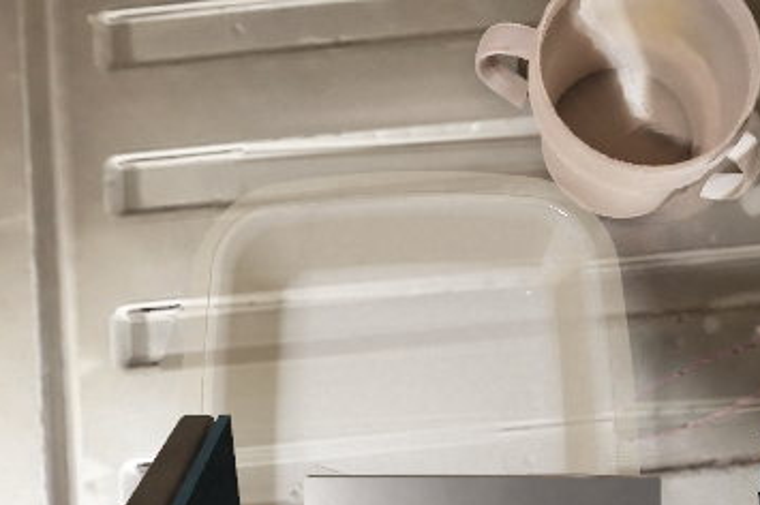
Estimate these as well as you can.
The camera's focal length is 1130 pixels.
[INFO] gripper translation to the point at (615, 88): Right 4.7 centimeters, up 0.9 centimeters and forward 30.5 centimeters
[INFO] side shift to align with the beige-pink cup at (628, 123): Right 5.2 centimeters
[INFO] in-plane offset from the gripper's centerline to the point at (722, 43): Right 8.1 centimeters and up 3.6 centimeters
